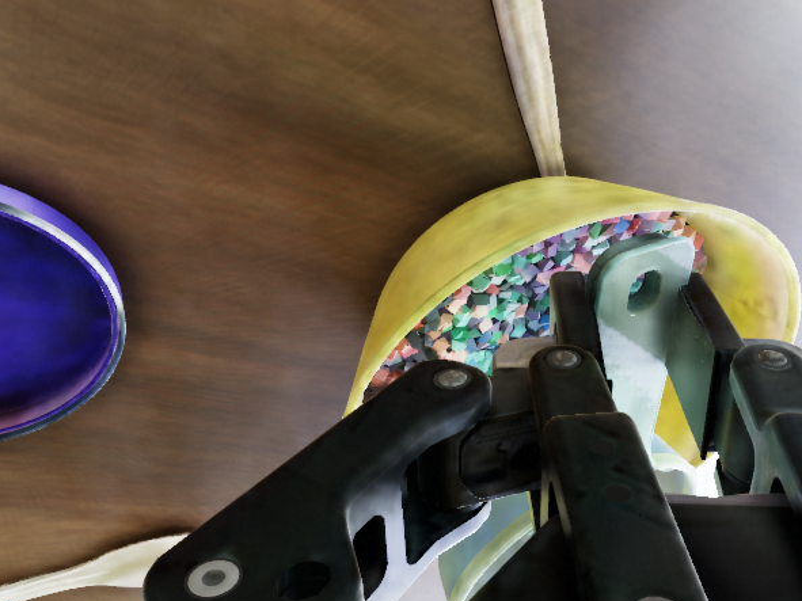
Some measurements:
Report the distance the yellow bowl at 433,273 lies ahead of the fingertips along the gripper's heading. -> ~5.7 cm.
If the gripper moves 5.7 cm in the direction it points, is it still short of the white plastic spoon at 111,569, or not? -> Yep.
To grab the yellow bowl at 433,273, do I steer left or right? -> Left.
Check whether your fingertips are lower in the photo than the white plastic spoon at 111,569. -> Nope.
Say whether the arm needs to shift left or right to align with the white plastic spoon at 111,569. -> Left.
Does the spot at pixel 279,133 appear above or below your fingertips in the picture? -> Above.
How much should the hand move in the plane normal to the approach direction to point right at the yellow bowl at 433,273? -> Left 4.6 cm / down 1.5 cm.
